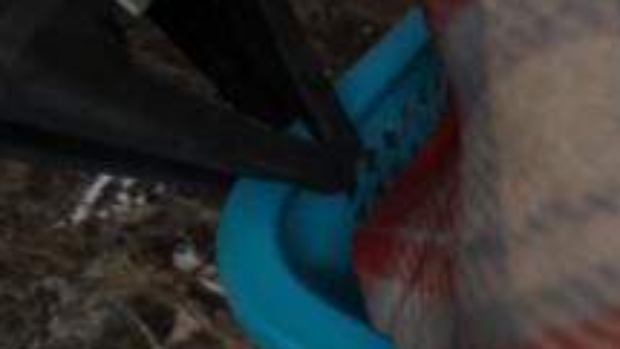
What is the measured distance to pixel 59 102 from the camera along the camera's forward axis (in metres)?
0.090

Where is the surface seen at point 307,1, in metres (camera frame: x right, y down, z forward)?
(0.000, -0.125, 0.413)

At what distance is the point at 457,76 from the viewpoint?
0.086 m

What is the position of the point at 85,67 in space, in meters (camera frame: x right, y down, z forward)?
(-0.034, -0.016, 0.090)

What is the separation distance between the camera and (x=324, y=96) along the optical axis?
13.1cm

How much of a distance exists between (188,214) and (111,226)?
0.040 m

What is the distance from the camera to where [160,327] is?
0.871 ft

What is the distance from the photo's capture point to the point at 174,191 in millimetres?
314

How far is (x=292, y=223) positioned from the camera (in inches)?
5.32

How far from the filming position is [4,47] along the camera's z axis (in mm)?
82

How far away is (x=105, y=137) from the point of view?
105mm

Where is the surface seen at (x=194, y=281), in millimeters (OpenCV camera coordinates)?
(-54, 52, 279)

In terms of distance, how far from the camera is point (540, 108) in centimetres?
6.7
